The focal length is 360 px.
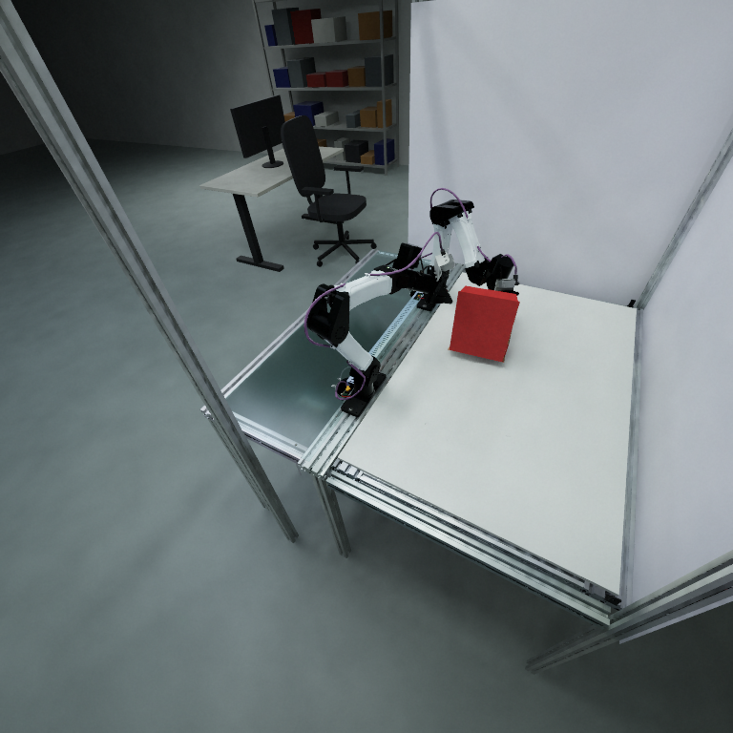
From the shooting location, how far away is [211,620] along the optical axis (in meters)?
1.413

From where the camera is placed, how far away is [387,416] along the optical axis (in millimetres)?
1122

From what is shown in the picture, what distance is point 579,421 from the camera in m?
1.060

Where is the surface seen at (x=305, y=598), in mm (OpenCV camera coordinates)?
(-246, 942, 1444)

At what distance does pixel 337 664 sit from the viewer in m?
1.290

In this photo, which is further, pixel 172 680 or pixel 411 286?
pixel 172 680

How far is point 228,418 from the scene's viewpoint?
998 mm

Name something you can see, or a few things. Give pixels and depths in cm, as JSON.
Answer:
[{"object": "box", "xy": [492, 329], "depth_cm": 115.0}]

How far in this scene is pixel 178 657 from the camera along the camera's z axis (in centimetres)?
133.9

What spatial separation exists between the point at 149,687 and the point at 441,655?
3.470ft

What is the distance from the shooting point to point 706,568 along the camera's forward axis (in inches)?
20.21

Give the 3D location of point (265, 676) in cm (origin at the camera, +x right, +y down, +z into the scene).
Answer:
(-36.2, 111.4, 128.2)

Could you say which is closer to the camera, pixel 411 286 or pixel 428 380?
pixel 411 286

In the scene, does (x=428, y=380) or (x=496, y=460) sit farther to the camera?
(x=428, y=380)

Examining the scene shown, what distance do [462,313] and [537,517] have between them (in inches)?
24.47

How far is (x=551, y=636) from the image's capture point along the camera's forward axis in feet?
4.283

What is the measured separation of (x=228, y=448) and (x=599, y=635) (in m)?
1.223

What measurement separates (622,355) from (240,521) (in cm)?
173.7
